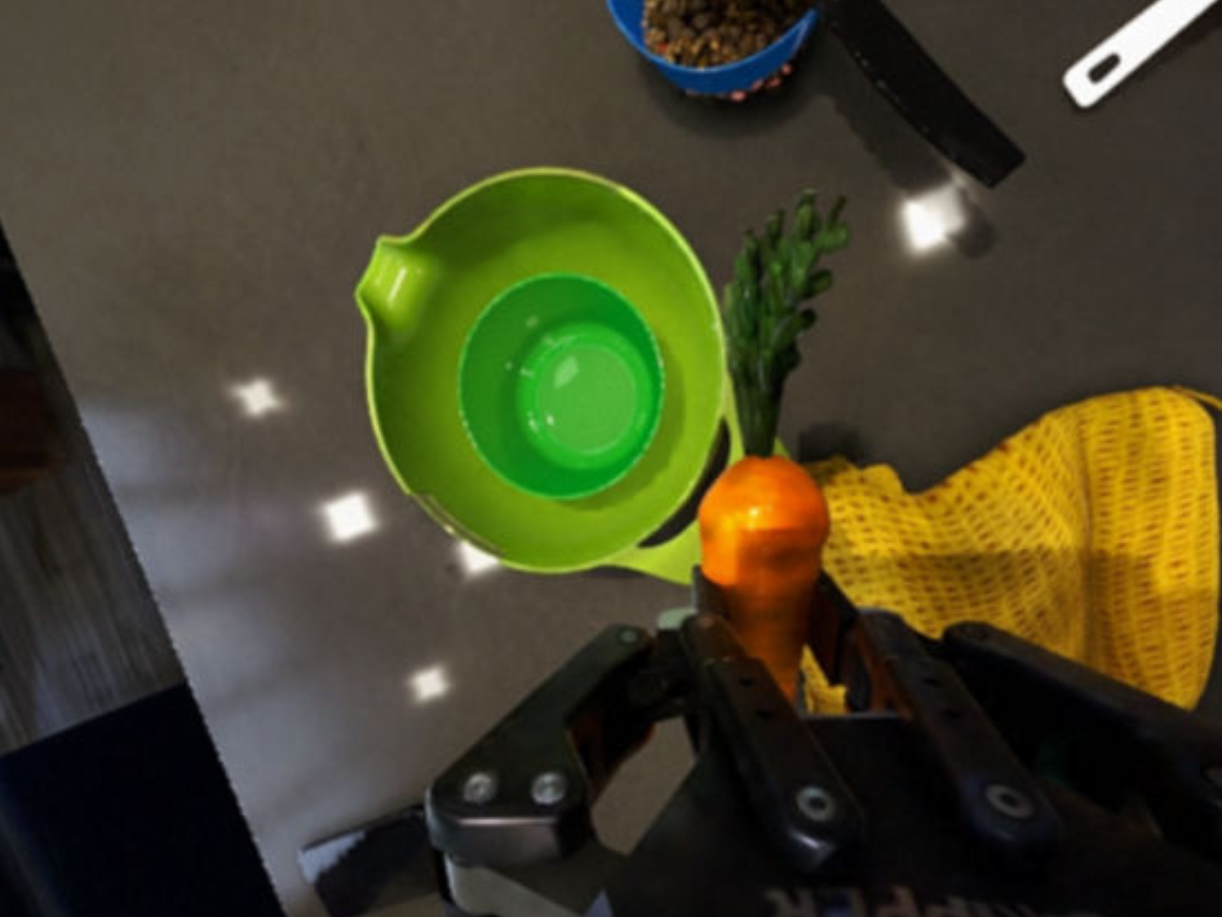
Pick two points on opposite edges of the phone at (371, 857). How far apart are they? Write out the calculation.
Real size ≈ 7.7 cm
Opposite edges: (360, 824), (388, 907)
Apparent size = √((388 - 360)² + (907 - 824)²) = 88 px
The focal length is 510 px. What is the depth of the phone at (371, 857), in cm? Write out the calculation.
Depth = focal length × real size / apparent size = 510 × 7.7 / 88 = 44.6 cm
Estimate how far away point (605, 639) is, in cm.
11.4
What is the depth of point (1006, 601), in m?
0.230
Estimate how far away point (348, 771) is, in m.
0.428
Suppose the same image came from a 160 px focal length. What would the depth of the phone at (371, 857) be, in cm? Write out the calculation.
Depth = focal length × real size / apparent size = 160 × 7.7 / 88 = 14.0 cm
